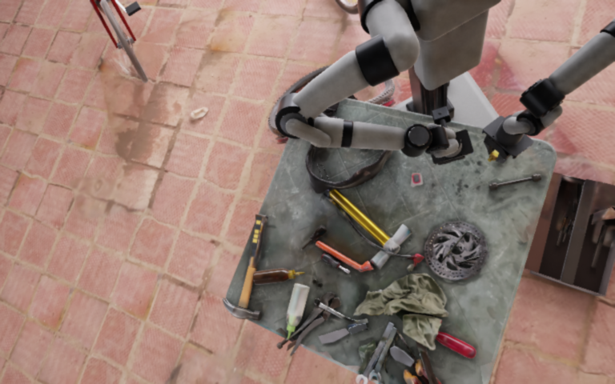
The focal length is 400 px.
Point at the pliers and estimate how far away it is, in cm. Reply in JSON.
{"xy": [297, 342], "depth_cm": 116.3}
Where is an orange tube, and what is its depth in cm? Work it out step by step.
Position in the image: (335, 254)
Edge pixels: (322, 249), (372, 269)
Size in the image = √((372 - 322)² + (269 - 249)²) = 54 px
True size ≈ 16.5 cm
Depth = focal length × true size / size in the image = 400 × 16.5 / 54 = 122.2 cm
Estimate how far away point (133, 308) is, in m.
2.202
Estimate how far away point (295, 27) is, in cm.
232.0
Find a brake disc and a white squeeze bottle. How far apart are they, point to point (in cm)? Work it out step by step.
Brake disc: at (448, 242), depth ≈ 111.2 cm
White squeeze bottle: at (301, 295), depth ≈ 117.2 cm
Gap across the image ≈ 44.2 cm
Depth gap = 117.2 - 111.2 = 6.0 cm
Straight-line distance = √(gap across the image² + depth gap²) = √(44.2² + 6.0²) = 44.6 cm
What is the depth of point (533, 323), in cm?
159.7
